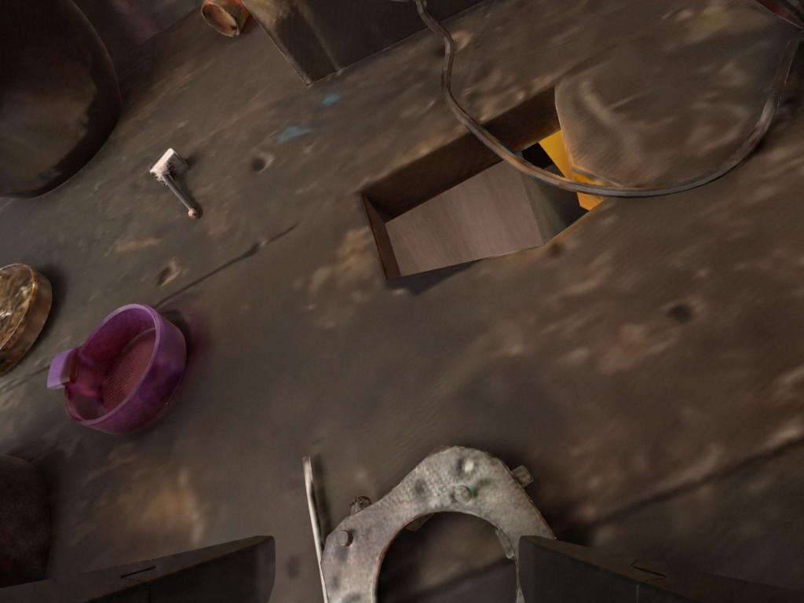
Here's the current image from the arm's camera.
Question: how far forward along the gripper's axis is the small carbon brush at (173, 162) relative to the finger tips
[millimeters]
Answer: 195

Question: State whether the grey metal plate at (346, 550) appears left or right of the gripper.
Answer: left

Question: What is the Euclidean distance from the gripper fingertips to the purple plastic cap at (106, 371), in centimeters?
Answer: 18.7

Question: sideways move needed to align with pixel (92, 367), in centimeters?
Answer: 13.8 left

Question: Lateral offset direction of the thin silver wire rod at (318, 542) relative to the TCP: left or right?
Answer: left

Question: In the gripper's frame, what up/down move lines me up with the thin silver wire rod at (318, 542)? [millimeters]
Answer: 20 down

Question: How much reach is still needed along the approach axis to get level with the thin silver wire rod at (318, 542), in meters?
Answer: 0.044

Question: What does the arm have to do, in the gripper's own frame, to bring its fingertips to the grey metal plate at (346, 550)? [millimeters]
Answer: 15 left / 15 down / 30 forward

